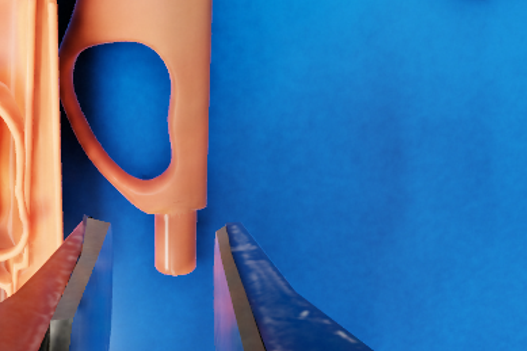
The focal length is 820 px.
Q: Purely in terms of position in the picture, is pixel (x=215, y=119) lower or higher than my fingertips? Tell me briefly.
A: Pixel (x=215, y=119) is higher in the picture.
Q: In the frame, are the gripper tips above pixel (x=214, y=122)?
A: No.
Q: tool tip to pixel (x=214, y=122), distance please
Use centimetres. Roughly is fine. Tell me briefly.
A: Measured from the fingertips, pixel (x=214, y=122) is 8 centimeters away.
